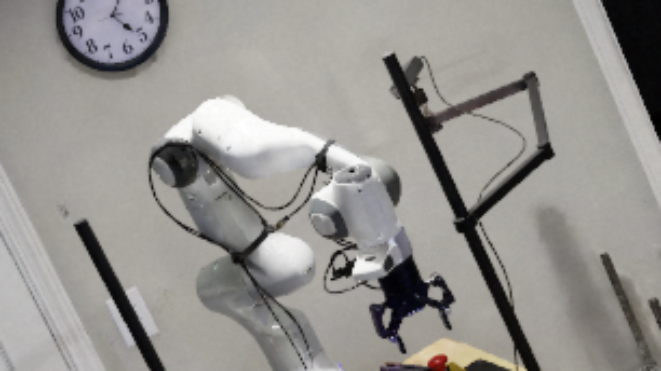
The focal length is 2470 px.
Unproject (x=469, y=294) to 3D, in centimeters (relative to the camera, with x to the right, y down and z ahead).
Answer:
(32.7, 25.6, 578.3)

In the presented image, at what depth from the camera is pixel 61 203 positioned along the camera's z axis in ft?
18.164

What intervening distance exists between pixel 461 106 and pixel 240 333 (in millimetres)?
905

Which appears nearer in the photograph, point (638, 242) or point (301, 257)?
point (301, 257)

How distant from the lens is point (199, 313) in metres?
5.660

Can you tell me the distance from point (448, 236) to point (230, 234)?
1.084 metres

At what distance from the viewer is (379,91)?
221.90 inches

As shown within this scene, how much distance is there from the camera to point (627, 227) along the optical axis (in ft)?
19.108

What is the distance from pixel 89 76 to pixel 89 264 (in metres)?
0.429

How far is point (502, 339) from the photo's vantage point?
582.3 cm

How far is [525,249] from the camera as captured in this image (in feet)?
18.985

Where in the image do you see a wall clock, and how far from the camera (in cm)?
[96,33], 545.8 cm

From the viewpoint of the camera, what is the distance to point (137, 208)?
557.8cm

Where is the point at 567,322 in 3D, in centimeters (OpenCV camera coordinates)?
(56.2, 32.6, 584.6)

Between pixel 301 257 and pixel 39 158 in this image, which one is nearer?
pixel 301 257

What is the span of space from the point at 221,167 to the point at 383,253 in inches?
21.53

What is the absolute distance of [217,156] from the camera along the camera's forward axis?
14.891 feet
